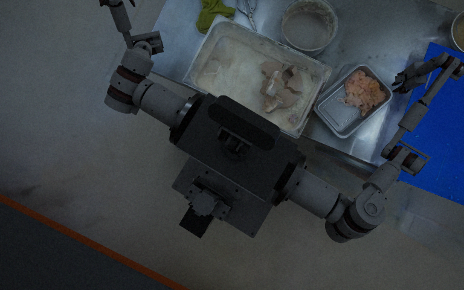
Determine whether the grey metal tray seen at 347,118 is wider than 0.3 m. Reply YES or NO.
NO.
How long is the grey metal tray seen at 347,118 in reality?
0.31 m.
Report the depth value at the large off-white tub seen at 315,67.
1.34 m.
